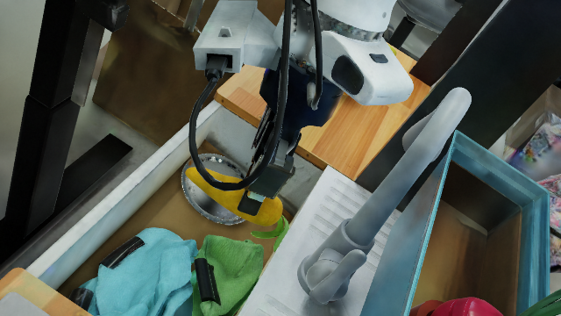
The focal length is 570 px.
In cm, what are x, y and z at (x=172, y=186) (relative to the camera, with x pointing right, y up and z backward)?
(-12.6, -3.3, -66.3)

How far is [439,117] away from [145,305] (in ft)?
0.94

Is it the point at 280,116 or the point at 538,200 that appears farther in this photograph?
the point at 538,200

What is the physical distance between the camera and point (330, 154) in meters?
0.69

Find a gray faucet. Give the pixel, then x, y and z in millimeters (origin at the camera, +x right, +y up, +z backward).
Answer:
[435,125], at (117, 25, -431)

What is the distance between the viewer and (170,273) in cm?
49.1

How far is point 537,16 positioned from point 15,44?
4.309ft

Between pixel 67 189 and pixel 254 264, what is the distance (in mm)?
745

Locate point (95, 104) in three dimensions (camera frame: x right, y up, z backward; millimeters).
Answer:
(-462, 134, -1423)

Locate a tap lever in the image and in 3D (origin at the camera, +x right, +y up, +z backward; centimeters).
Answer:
(329, 275), at (4.0, -9.5, -46.5)

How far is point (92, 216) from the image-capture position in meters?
0.51

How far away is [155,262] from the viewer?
0.55 metres

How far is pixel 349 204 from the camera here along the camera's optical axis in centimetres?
64.5

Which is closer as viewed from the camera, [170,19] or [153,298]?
[153,298]

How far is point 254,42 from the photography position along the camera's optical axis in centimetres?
47.2

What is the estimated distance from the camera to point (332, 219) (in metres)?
0.62

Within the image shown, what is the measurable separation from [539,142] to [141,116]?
1338mm

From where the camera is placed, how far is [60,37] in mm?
763

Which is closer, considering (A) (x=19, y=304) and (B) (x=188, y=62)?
(A) (x=19, y=304)
